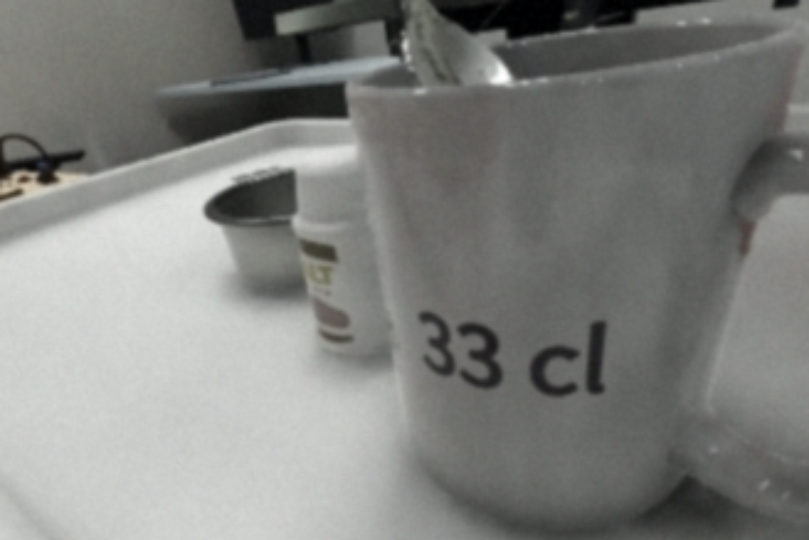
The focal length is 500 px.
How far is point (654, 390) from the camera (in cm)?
9.5
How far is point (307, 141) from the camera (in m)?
0.57
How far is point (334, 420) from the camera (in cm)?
16.0
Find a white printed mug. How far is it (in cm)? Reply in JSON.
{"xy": [610, 223], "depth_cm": 7.4}
